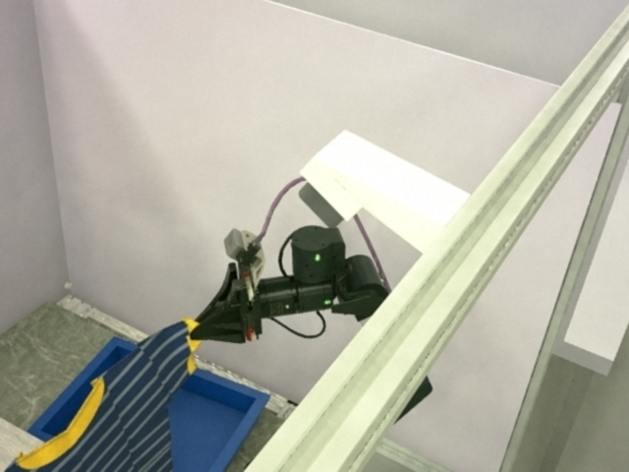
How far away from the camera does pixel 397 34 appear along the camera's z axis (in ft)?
5.984

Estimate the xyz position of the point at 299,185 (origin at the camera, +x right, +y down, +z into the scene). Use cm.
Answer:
(-2.7, -9.1, 150.5)

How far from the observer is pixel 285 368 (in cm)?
177.7

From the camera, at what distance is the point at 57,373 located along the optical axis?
5.858 ft

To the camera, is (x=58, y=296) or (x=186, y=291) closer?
(x=186, y=291)

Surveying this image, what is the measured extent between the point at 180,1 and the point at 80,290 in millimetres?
852

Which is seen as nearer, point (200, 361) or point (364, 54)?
point (364, 54)

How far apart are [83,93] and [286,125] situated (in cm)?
47.0

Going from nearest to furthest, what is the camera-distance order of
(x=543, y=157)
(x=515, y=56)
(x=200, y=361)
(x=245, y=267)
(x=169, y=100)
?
(x=543, y=157) < (x=245, y=267) < (x=169, y=100) < (x=515, y=56) < (x=200, y=361)

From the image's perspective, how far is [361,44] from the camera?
1.300m

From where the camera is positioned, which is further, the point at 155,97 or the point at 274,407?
the point at 274,407

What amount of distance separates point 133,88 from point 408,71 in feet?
1.887

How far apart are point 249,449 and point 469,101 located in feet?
2.720

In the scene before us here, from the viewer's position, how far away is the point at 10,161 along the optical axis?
66.96 inches

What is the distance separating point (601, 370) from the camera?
6.526ft

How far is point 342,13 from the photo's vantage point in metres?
1.865

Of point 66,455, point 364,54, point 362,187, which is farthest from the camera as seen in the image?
point 364,54

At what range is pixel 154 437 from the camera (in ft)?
4.067

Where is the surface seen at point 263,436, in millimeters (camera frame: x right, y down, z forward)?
(-102, 404, 1696)

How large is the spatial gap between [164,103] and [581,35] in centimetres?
81.2

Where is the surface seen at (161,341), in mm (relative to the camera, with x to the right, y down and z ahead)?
(-214, 148, 1178)

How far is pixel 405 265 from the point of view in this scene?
1.477 m

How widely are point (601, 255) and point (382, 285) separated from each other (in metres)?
1.301
